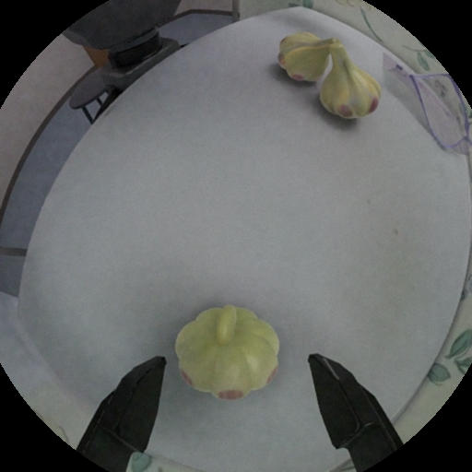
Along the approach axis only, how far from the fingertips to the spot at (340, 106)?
For the fingertips to be even with the spot at (340, 106), the arm must advance 67 mm.
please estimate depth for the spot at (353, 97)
The distance from the camera to the spot at (353, 97) comes out to 103 mm.
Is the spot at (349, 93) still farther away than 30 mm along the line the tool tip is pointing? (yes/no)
yes
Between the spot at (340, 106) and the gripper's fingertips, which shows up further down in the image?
The gripper's fingertips are further down in the image.
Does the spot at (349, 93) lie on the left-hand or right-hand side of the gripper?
From the hand's current position, the spot at (349, 93) is to the right.
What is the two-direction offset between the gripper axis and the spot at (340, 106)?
You point straight at the spot at (340, 106) after moving 92 mm to the right and 173 mm up.
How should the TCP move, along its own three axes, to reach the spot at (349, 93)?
Using the gripper's own axes, the move from the fingertips to the spot at (349, 93) is 96 mm to the right, 182 mm up and 54 mm forward.
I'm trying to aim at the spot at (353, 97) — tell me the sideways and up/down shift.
To center the spot at (353, 97) on the tool axis, the gripper moves 99 mm to the right and 178 mm up.
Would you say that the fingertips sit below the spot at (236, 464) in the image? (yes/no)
No.
